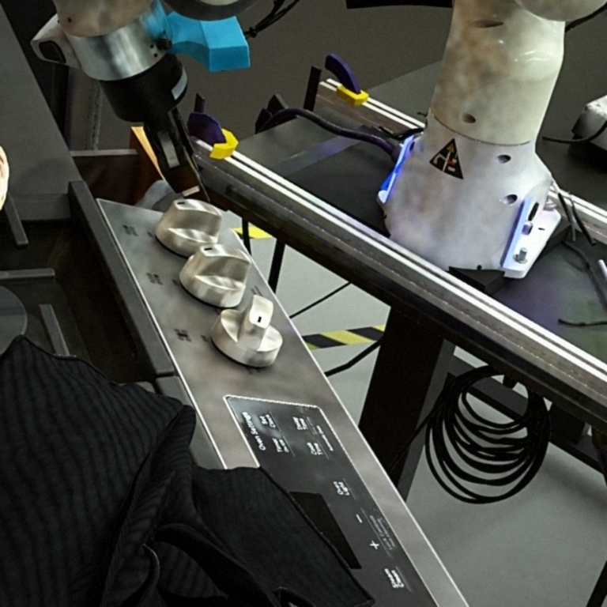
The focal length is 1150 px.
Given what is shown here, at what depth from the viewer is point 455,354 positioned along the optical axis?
99.36 inches

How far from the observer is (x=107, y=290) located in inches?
33.71

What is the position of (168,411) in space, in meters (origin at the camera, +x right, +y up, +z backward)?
(-0.072, -0.058, -0.617)

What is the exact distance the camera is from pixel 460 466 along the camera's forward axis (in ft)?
7.271

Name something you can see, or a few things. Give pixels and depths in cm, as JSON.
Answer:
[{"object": "stove knob", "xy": [254, 330], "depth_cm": 80.8}]

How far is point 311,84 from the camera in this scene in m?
1.476

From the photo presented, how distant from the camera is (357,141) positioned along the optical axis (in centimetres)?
140.8

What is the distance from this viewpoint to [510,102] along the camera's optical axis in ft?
3.527

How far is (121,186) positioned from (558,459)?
1.281 meters

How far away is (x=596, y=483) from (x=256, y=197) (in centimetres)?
127.3

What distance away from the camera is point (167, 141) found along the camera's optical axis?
1039 mm

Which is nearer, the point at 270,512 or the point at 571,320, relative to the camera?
the point at 270,512

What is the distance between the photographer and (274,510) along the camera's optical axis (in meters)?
0.618

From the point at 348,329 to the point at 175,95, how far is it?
153.8 cm

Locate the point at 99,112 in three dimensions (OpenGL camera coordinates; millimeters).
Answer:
(-305, 286, -1718)

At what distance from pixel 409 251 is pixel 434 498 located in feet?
3.454

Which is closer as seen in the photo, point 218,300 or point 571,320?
point 218,300

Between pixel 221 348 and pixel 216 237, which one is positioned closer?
pixel 221 348
